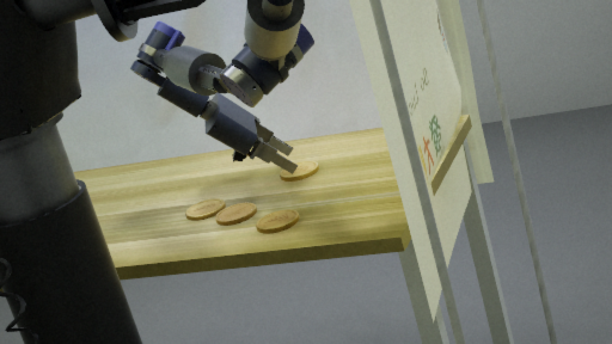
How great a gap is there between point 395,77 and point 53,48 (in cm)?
47.3

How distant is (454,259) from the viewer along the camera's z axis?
3.285 metres

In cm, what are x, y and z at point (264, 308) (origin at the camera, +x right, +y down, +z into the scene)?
(-12.3, 40.7, 331.9)

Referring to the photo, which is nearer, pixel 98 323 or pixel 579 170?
pixel 98 323

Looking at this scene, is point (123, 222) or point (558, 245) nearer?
point (123, 222)

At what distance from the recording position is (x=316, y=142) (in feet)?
7.405

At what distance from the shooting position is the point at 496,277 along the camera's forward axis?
7.477 feet

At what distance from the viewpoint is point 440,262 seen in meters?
1.679

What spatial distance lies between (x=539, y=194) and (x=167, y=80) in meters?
1.850

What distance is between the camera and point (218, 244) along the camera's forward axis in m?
1.896

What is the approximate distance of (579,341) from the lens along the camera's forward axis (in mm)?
2703

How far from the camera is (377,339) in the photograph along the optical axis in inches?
116.89

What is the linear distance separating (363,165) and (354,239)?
322mm

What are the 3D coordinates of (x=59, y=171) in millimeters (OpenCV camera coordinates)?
(-337, -1, 1524)

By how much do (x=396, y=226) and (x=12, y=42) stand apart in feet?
2.245

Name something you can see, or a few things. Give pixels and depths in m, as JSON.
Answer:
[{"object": "wooden coaster", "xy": [312, 169], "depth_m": 2.090}]

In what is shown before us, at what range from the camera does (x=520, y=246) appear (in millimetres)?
3251

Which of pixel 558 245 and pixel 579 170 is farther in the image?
pixel 579 170
